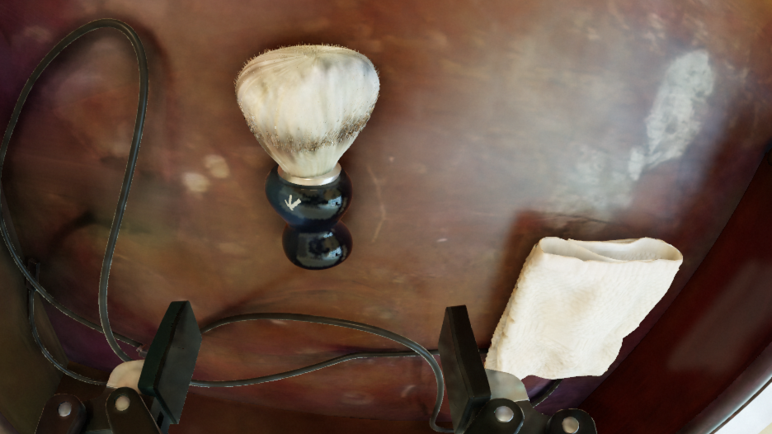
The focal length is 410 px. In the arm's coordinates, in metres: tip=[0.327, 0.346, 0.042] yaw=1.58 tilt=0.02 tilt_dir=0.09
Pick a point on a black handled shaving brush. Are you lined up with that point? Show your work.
Black handled shaving brush: at (314, 128)
Where the gripper would land: (324, 223)
Offset right in the picture ~ -0.002 m
Offset up in the picture ~ 0.052 m
Picture right, in the arm's axes = (cos(yaw), sin(yaw)) = (cos(1.58), sin(1.58)) = (-0.009, 1.000)
Picture up, in the arm's axes = (-sin(yaw), cos(yaw)) = (-1.000, -0.009)
Move = offset right * picture right + offset up * picture up = -0.002 * (-0.009, 1.000) + 0.052 * (-1.000, -0.009) = (-0.052, -0.002) m
New position = tip + move = (0.327, 0.346) + (-0.052, -0.002) = (0.275, 0.344) m
Distance to move = sqrt((-0.052)**2 + (-0.002)**2) = 0.052 m
Lined up (within 0.02 m)? 0.052 >= 0.02, so no
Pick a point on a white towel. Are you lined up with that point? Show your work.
White towel: at (568, 294)
Where the gripper would land: (324, 223)
Offset right in the picture ~ 0.146 m
Offset up in the picture ~ -0.060 m
Picture right, in the arm's axes = (cos(yaw), sin(yaw)) = (cos(1.58), sin(1.58)) = (-0.009, 1.000)
Picture up, in the arm's axes = (-sin(yaw), cos(yaw)) = (-1.000, -0.009)
Move = offset right * picture right + offset up * picture up = 0.146 * (-0.009, 1.000) + (-0.060) * (-1.000, -0.009) = (0.059, 0.147) m
New position = tip + move = (0.327, 0.346) + (0.059, 0.147) = (0.386, 0.493) m
Distance to move = sqrt(0.059**2 + 0.147**2) = 0.158 m
Lined up (within 0.02 m)? 0.158 >= 0.02, so no
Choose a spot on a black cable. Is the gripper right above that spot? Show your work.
Black cable: at (106, 22)
Where the gripper would land: (324, 223)
Offset right in the picture ~ -0.104 m
Offset up in the picture ~ 0.094 m
Picture right, in the arm's axes = (cos(yaw), sin(yaw)) = (cos(1.58), sin(1.58)) = (-0.009, 1.000)
Picture up, in the arm's axes = (-sin(yaw), cos(yaw)) = (-1.000, -0.009)
Move = offset right * picture right + offset up * picture up = -0.104 * (-0.009, 1.000) + 0.094 * (-1.000, -0.009) = (-0.093, -0.105) m
New position = tip + move = (0.327, 0.346) + (-0.093, -0.105) = (0.234, 0.241) m
Distance to move = sqrt((-0.093)**2 + (-0.105)**2) = 0.140 m
Lined up (within 0.02 m)? 0.140 >= 0.02, so no
